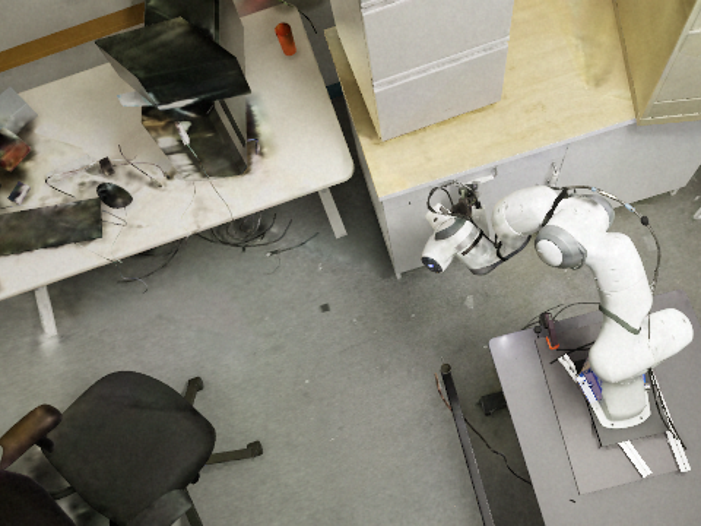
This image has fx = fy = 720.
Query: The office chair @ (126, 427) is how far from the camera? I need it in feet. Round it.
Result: 8
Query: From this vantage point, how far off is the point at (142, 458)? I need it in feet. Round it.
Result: 8
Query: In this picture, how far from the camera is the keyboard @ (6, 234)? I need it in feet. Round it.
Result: 8
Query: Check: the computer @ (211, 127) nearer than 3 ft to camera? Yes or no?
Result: no
